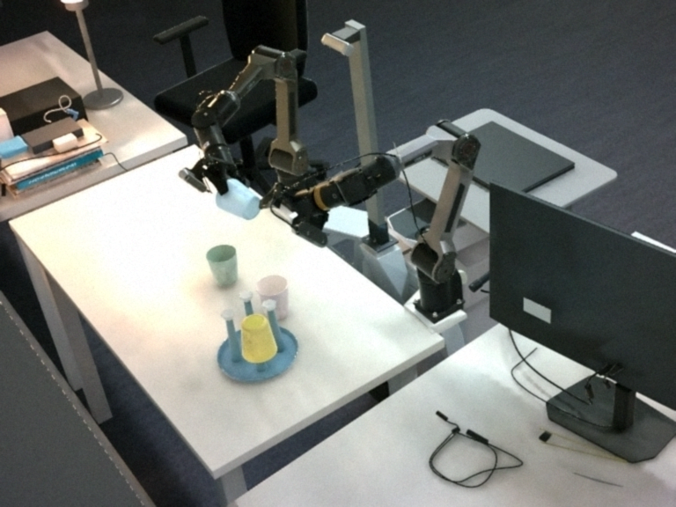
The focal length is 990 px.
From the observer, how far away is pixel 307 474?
192.9cm

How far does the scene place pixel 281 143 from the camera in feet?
8.41

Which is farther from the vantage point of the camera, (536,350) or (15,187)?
(15,187)

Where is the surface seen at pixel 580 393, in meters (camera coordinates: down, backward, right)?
(0.285, -2.020, 0.495)

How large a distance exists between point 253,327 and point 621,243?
0.78 m

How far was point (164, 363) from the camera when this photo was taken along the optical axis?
2233mm

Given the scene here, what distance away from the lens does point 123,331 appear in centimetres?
234.0

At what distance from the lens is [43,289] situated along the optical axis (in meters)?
3.06

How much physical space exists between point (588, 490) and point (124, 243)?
1.39 m

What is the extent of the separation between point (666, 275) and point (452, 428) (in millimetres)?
544

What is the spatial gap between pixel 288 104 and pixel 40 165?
2.777ft

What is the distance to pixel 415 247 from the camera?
7.234ft

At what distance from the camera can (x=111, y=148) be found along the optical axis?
10.091ft

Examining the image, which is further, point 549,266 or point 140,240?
point 140,240

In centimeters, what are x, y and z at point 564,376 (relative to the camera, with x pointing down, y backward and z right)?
(25.7, -207.2, 47.4)

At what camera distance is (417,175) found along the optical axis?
2.63 meters
